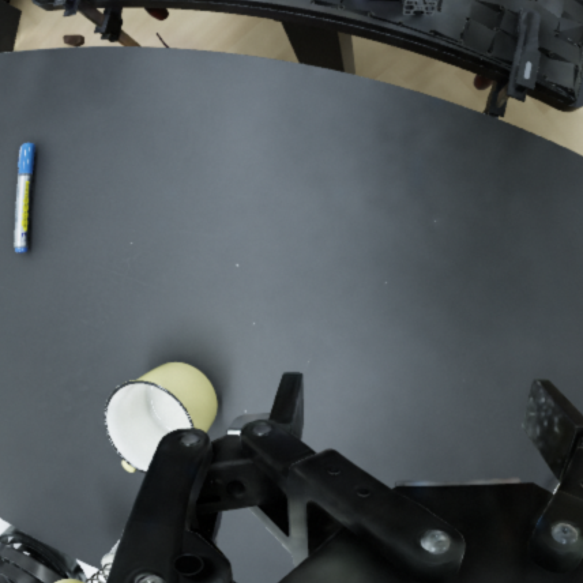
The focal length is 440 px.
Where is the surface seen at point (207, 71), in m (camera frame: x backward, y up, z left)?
(-0.412, 0.227, 0.089)

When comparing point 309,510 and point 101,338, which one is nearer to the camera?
point 309,510

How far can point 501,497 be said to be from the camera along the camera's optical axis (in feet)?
0.265

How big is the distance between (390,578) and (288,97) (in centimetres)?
41.5

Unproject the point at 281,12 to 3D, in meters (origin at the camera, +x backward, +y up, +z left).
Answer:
(-0.404, 0.295, 0.018)

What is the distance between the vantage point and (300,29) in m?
0.566

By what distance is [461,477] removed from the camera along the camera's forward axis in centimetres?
41.5

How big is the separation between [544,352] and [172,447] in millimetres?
401

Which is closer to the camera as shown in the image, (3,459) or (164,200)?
(164,200)

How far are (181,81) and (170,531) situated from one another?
0.445 m

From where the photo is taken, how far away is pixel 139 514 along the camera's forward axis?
0.078m

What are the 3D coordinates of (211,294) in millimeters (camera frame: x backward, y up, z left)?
(-438, -2, 80)

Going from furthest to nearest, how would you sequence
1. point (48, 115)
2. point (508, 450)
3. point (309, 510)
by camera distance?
point (48, 115)
point (508, 450)
point (309, 510)

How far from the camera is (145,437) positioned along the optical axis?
1.381ft

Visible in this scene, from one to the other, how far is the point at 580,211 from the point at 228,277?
0.356 metres

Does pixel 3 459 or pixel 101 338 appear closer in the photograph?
pixel 101 338

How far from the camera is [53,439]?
50.1 centimetres

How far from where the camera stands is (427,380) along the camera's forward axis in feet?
1.347

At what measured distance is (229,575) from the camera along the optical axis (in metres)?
0.065

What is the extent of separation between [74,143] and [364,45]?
2.964 ft

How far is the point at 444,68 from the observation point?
103.7cm

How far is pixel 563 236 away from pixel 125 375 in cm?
48.3

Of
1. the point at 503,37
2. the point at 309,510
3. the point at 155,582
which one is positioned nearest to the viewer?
the point at 155,582
